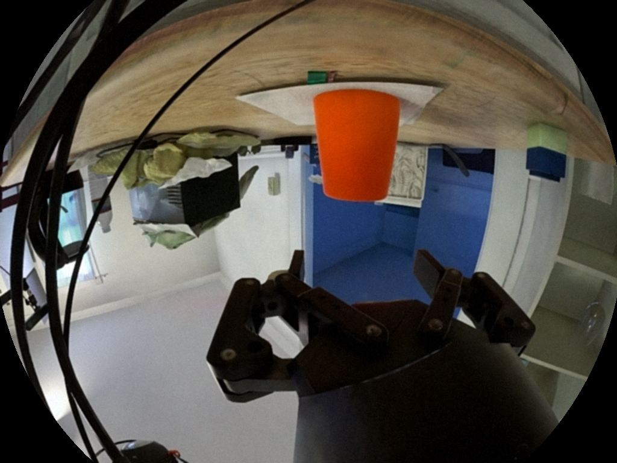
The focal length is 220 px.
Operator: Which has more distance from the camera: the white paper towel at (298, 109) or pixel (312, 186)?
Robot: Pixel (312, 186).
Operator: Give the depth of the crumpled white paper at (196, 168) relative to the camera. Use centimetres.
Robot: 32.1 centimetres.
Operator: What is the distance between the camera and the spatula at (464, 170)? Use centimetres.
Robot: 39.7 centimetres.
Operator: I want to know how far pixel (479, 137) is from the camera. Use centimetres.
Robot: 23.2 centimetres.
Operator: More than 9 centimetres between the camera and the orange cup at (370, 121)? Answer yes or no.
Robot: Yes.
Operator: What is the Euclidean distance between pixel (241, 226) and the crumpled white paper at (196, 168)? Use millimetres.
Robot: 1778 millimetres.
